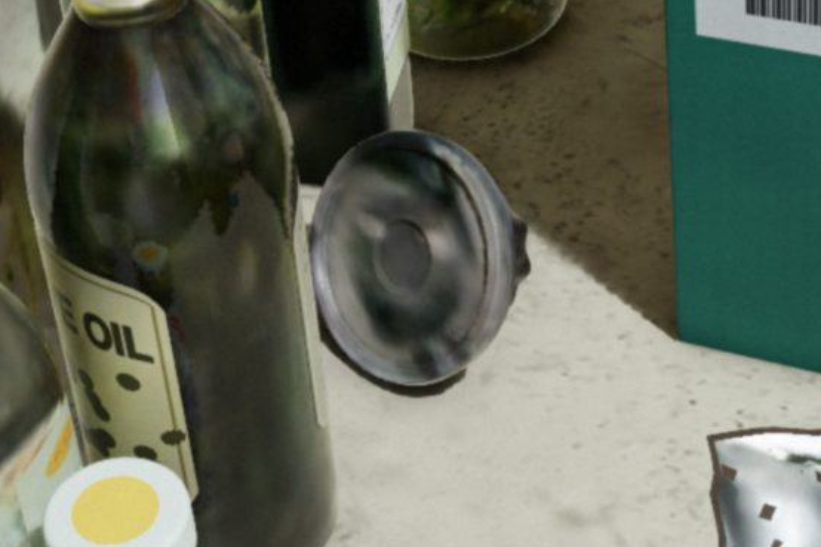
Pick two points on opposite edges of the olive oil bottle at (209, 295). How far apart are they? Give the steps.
True span ≈ 8.1 cm
Edge pixels: (54, 317), (312, 281)
Span in pixels = √((312 − 54)² + (317 − 281)²) = 260 px
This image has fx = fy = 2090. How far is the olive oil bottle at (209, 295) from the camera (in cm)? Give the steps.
Distance from the camera = focal length × true span ÷ span in pixels = 2090 × 8.1 ÷ 260 = 65.1 cm
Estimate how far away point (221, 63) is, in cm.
60.6
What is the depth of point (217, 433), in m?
0.65
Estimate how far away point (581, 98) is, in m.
0.91
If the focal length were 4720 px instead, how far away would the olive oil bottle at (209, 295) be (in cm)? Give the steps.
Distance from the camera = focal length × true span ÷ span in pixels = 4720 × 8.1 ÷ 260 = 147.0 cm
